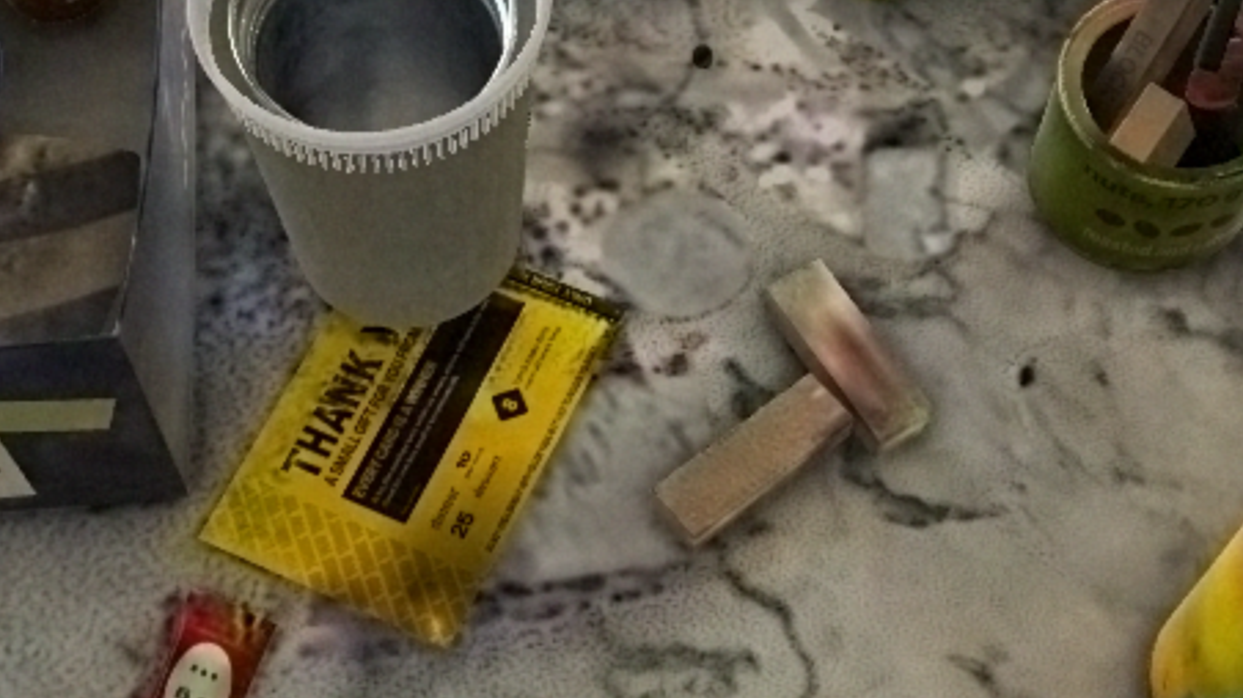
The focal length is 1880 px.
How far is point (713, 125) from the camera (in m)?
0.752
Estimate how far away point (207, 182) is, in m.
0.752
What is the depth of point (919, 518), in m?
0.681
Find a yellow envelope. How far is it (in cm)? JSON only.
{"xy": [400, 504], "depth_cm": 69.0}
